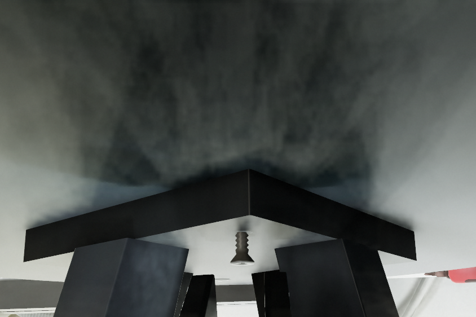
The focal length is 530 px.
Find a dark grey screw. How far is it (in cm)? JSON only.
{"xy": [242, 251], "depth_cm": 17.2}
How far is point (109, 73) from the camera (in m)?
0.100
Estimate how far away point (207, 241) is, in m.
0.190
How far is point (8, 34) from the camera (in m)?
0.087
